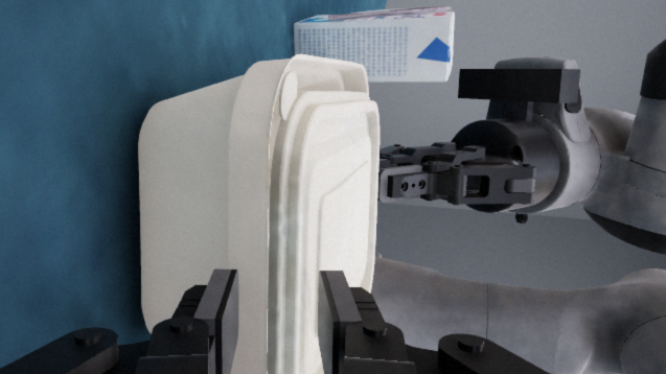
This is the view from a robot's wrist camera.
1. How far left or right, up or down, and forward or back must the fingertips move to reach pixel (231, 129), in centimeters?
1.5 cm to the left, 5.0 cm up, 2.3 cm forward
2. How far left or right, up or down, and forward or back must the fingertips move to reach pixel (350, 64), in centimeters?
3.5 cm to the right, 7.2 cm up, 13.3 cm forward
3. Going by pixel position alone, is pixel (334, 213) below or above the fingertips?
above
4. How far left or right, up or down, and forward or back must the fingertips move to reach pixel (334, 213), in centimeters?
2.2 cm to the right, 1.0 cm up, 7.3 cm forward
